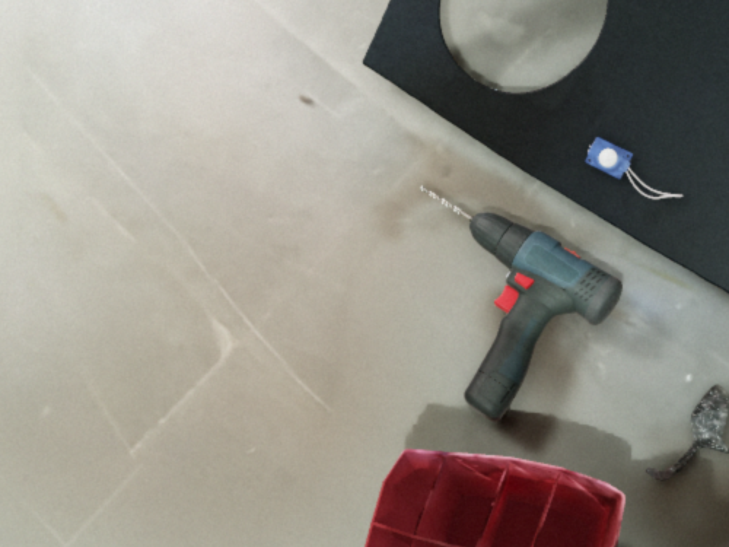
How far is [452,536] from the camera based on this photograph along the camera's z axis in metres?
1.148

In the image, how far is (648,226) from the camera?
3.933ft

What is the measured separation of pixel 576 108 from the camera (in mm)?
1224

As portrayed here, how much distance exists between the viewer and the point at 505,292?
1193 mm

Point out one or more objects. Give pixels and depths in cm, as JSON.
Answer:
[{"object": "red plastic bin", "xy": [477, 521], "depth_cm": 114.8}]

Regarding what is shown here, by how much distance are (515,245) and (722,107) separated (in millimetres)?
244

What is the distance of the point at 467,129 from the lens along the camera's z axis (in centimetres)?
127.3

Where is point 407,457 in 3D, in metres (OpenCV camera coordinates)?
(0.039, 0.167, 1.065)

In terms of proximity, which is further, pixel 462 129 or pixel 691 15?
pixel 462 129

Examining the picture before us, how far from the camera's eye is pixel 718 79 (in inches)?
45.92

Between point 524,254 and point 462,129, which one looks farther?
point 462,129

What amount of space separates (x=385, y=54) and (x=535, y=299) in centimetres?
33.1

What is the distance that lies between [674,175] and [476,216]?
0.667 feet

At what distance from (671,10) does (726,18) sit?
5.5 cm

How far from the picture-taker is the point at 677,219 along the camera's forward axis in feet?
3.894

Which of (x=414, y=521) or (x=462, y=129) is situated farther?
(x=462, y=129)

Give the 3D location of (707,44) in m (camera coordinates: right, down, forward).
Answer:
(0.339, -0.225, 1.169)

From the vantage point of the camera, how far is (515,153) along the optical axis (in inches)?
49.30
